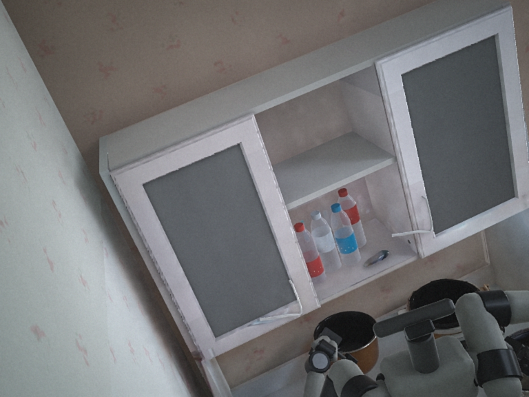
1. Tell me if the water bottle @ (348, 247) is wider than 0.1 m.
No
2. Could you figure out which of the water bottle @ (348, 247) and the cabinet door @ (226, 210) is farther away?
water bottle
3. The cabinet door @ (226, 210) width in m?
0.38
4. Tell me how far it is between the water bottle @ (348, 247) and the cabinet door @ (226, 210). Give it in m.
0.47
